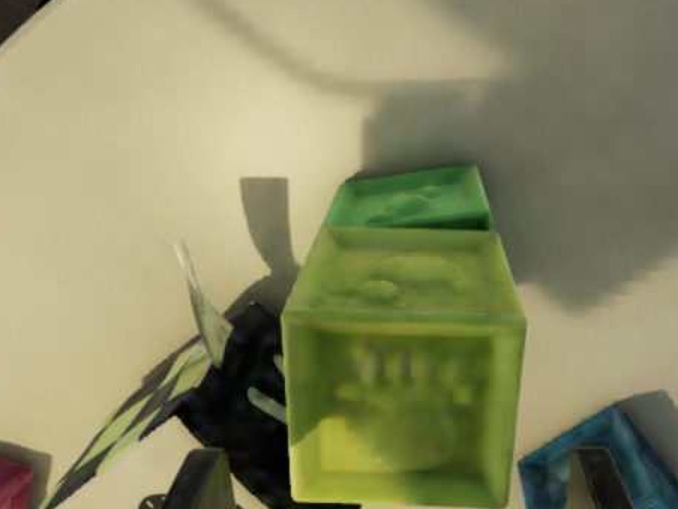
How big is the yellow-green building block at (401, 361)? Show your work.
Physical size ~ 7.4 cm
Endpoints: (397, 504), (406, 228)
Apparent size = sqrt((406 - 397)**2 + (504 - 228)**2) = 276 px
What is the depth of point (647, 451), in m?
0.271
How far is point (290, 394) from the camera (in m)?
0.137
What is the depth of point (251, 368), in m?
0.207
